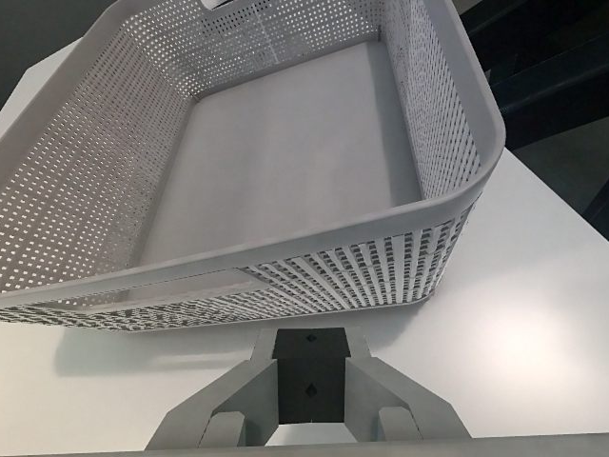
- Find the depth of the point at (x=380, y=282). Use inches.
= 5.3
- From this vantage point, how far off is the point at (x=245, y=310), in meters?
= 0.179
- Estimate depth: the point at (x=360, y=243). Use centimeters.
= 9.3
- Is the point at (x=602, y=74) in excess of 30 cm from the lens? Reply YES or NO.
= YES
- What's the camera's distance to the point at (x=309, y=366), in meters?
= 0.069
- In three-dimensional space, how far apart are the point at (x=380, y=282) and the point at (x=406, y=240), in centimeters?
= 4.5
